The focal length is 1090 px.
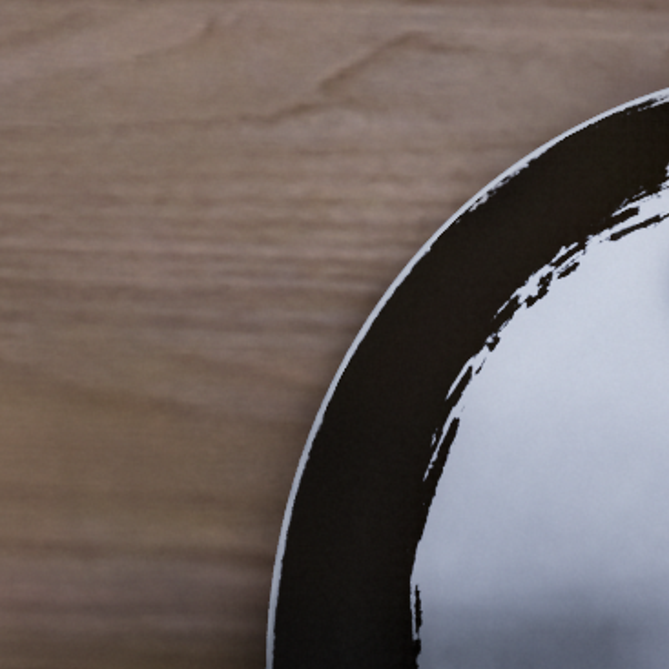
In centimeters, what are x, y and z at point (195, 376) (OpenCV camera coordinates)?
(-2.9, 0.9, 24.0)

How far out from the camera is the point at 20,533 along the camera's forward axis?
0.231m

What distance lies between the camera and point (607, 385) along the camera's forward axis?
235 millimetres

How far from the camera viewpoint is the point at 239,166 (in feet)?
0.834

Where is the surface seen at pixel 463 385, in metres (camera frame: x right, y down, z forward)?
(0.028, 0.011, 0.231)

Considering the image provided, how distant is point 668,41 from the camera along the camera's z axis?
0.862 feet

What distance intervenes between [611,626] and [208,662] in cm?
8.3

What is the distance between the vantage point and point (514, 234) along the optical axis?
0.770ft

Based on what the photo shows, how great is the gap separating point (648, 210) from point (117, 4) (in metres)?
0.131

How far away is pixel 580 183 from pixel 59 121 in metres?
0.117

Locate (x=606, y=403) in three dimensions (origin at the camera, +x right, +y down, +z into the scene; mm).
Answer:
(59, 15, 234)

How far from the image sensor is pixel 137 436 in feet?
0.776

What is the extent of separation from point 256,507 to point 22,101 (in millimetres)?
106

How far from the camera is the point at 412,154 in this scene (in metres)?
0.255

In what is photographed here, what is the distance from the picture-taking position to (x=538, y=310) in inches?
9.30

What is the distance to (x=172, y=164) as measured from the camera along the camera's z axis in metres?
0.254
